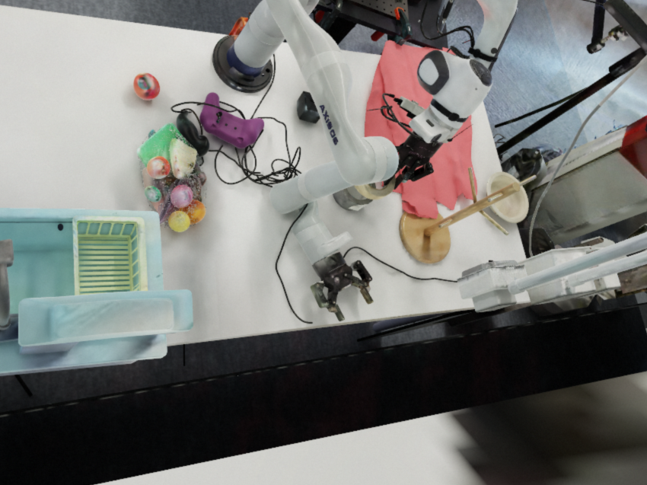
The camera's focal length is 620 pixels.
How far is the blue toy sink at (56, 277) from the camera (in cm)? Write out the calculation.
Real size: about 29.2 cm
Edge pixels: (55, 370), (58, 208)
Size in the image = sqrt((58 - 55)^2 + (370 - 208)^2) = 162 px
Depth = focal length * real size / size in the image = 620 * 29.2 / 162 = 111.8 cm
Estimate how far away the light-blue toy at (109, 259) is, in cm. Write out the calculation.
Real size: about 14.3 cm
Edge pixels: (108, 216), (111, 290)
Size in the image = sqrt((111 - 108)^2 + (290 - 216)^2) = 74 px
Depth = focal length * real size / size in the image = 620 * 14.3 / 74 = 119.8 cm
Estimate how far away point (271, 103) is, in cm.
156.9
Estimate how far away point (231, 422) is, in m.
2.000
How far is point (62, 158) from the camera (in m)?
1.281
